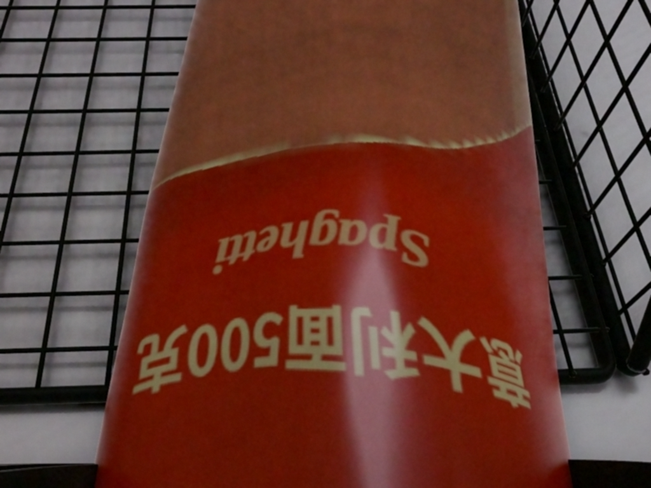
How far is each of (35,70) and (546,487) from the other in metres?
0.16

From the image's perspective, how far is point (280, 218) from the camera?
97 mm

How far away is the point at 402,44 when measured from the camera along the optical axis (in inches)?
4.71

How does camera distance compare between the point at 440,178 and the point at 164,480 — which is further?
the point at 440,178

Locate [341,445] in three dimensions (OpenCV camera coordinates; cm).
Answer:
(0.2, 2.5, 7.7)

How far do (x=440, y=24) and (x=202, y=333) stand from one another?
0.08m

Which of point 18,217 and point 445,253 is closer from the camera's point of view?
point 445,253

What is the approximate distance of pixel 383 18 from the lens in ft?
0.40

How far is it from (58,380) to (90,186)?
4.7 centimetres

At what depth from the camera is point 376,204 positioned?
9.5 centimetres

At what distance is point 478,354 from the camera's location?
0.285 ft

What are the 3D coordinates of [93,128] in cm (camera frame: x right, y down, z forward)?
(-5.8, -2.9, 15.6)

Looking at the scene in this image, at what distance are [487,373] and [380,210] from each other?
0.094 ft

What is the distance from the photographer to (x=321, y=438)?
0.08 m

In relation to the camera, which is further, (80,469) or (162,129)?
(162,129)

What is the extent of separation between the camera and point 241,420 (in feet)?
0.27

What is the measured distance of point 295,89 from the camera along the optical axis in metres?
0.11
